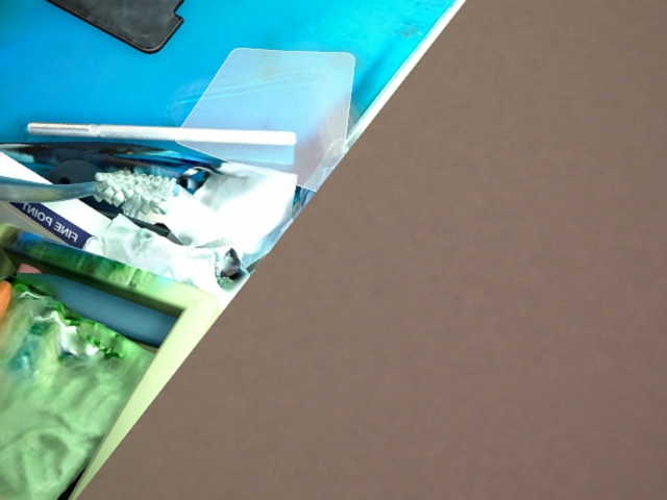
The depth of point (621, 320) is 28.2 cm.
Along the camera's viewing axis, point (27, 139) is 63.0 cm out.
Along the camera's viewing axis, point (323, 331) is 27.8 cm out.
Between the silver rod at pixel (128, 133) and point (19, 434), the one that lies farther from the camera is the silver rod at pixel (128, 133).
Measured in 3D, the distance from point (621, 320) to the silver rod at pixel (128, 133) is 37.8 cm.
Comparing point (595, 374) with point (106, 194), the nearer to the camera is point (595, 374).
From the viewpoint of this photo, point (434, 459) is 26.7 cm away.
